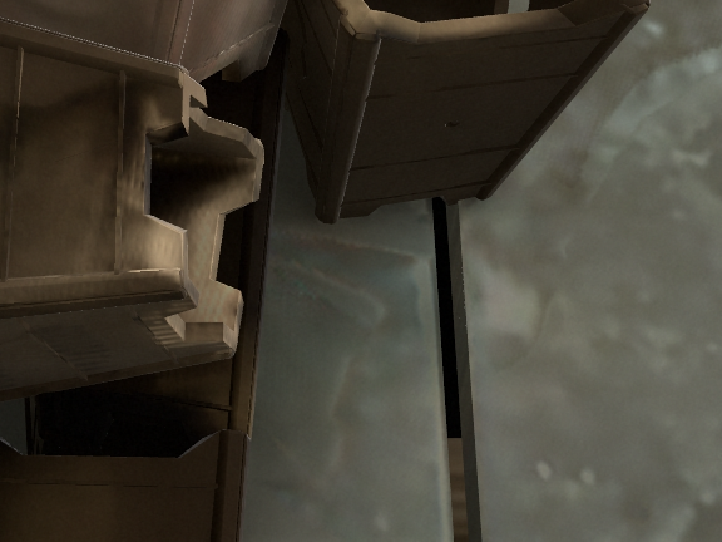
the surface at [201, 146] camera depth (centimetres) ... 69.8
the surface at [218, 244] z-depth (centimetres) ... 69.7
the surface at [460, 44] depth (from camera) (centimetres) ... 71.3
